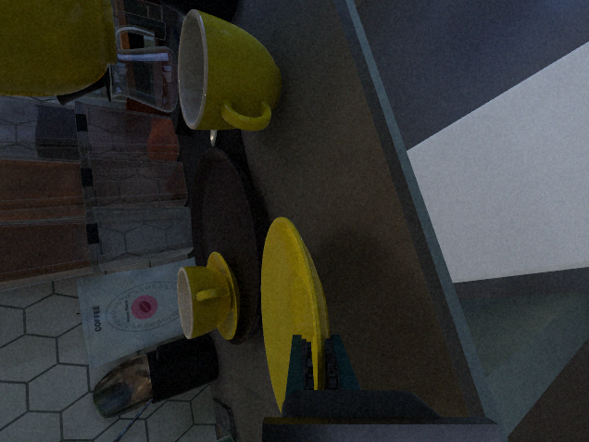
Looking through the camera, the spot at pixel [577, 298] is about 67.4 centimeters away.
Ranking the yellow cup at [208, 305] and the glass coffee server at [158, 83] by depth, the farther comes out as the glass coffee server.
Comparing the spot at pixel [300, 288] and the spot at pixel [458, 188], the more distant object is the spot at pixel [458, 188].
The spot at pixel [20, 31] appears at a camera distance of 12.9 centimeters.
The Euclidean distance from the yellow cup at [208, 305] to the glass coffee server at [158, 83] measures 35.6 centimeters.
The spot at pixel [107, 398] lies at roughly 51.1 centimeters from the camera.
